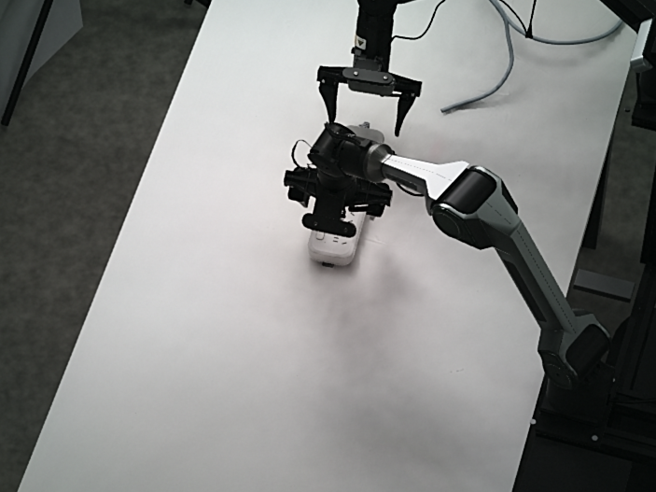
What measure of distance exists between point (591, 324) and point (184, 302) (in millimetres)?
648

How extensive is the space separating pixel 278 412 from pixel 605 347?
1.645 ft

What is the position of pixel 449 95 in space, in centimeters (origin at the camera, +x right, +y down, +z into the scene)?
(19.6, -24.2, 423.0)

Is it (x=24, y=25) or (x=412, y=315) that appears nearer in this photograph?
(x=412, y=315)

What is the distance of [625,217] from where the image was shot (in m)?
5.00

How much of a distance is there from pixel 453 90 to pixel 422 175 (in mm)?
567

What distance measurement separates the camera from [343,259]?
4.03m

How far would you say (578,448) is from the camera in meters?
3.86

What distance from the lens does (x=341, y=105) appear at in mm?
4221

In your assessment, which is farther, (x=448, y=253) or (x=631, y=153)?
(x=631, y=153)

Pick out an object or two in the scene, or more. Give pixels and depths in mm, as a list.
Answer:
- grey power cord (470,100): 4210 mm

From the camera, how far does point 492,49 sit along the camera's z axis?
4282mm

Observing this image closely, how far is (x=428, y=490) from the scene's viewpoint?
12.562 ft

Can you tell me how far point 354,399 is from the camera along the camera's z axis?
3.92 m

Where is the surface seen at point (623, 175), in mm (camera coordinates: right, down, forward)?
(571, -135, 5057)

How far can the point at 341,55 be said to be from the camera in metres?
4.28

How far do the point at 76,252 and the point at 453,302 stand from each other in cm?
117.1

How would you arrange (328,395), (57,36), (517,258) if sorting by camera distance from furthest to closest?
(57,36), (328,395), (517,258)
